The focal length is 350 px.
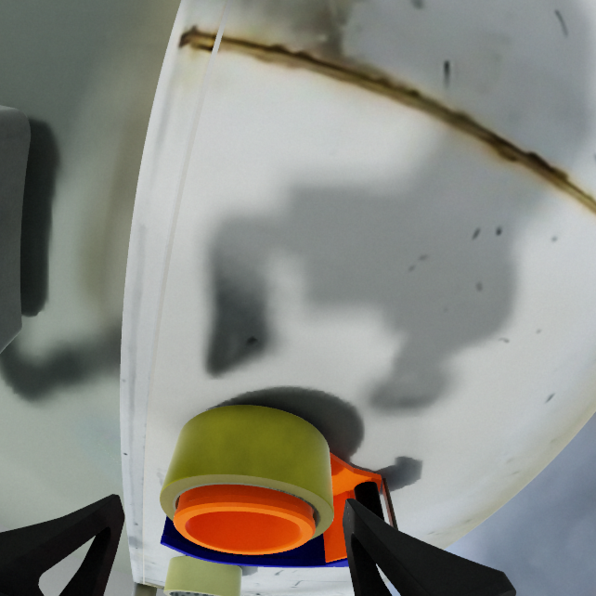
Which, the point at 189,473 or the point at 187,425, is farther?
the point at 187,425

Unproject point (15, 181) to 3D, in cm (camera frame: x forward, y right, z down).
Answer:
(42.1, -46.7, -18.7)

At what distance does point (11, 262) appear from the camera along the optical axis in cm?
49.0

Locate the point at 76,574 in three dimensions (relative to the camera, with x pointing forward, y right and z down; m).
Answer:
(0.080, -0.075, 0.103)

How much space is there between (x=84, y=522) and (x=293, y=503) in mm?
97

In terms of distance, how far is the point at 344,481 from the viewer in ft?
0.718

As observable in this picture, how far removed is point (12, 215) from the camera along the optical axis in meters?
0.448

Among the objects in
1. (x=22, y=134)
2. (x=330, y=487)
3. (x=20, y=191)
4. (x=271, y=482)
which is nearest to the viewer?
(x=271, y=482)

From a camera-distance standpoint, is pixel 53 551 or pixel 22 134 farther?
pixel 22 134

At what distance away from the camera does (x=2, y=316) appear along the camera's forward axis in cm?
50.1

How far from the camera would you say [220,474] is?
0.461 ft

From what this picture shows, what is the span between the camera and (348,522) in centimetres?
11.3

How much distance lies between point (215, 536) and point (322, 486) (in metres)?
0.077

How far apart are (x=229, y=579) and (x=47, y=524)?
0.337m

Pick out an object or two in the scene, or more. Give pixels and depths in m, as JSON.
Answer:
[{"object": "yellow tape roll", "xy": [290, 454], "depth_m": 0.158}]

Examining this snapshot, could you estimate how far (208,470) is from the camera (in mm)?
143

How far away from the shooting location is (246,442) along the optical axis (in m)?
0.157
